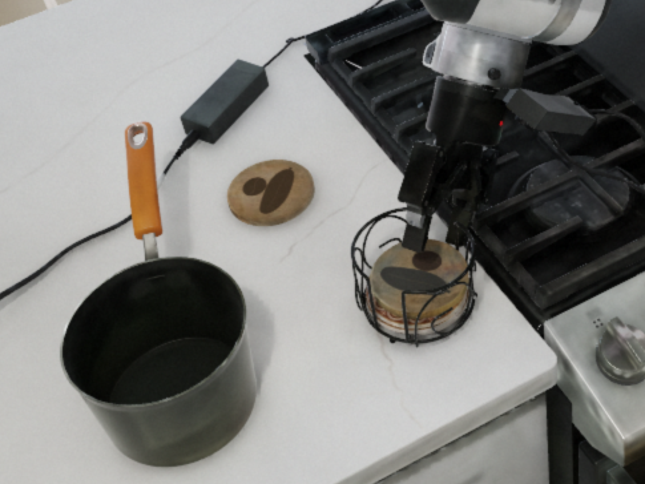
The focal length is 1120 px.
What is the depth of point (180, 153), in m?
1.339
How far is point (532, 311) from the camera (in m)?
1.103
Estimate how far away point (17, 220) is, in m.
1.312
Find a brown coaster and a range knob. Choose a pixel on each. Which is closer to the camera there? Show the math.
Brown coaster: at (256, 188), depth ≈ 128.6 cm
Range knob: at (631, 346), depth ≈ 102.4 cm
Comparison: 102.4 < 128.6
Closer to the camera: range knob
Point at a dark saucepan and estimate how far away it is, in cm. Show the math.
Location: (141, 375)
Edges: (60, 349), (215, 265)
Size in the image = √((215 − 60)² + (349 − 265)²) = 176 px
Real size ≈ 15.9 cm
Depth = focal length × real size ÷ size in the image = 1120 × 15.9 ÷ 176 = 101.2 cm
